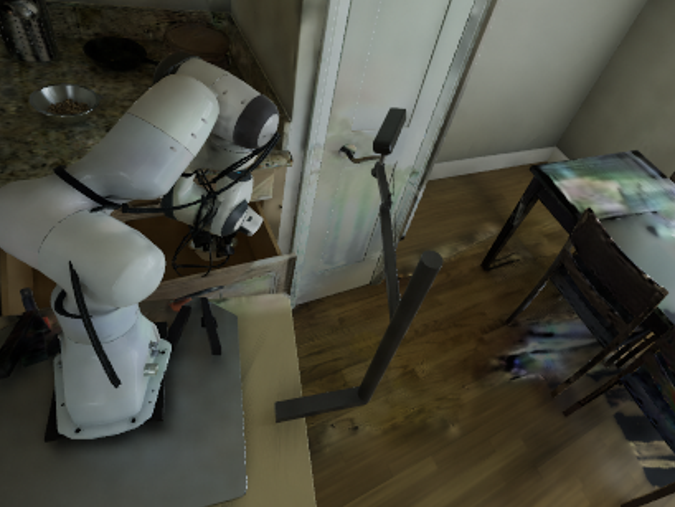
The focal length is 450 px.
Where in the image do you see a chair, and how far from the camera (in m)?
[660, 380], 1.442 m

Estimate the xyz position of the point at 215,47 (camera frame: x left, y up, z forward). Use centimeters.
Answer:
(37.4, 67.6, 152.7)

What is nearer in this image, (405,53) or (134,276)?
(134,276)

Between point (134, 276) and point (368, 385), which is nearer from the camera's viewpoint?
point (134, 276)

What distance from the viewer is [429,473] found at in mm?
1739

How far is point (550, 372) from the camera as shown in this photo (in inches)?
81.55

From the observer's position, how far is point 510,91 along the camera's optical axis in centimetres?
247.5

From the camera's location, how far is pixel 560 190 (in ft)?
5.884

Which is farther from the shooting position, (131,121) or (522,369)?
(522,369)

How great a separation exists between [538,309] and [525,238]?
1.731 ft

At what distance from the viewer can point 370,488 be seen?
1.690m

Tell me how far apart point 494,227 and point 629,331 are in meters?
1.213

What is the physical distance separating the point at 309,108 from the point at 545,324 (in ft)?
5.625

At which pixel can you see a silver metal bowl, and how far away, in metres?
[65,91], 1.318 metres

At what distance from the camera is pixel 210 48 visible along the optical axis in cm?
151.6

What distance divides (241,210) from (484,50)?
1669mm

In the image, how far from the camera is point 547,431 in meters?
1.887

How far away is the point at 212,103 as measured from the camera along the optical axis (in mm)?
753

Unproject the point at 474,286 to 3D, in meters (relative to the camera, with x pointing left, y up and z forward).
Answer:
(-0.752, -0.171, 2.337)
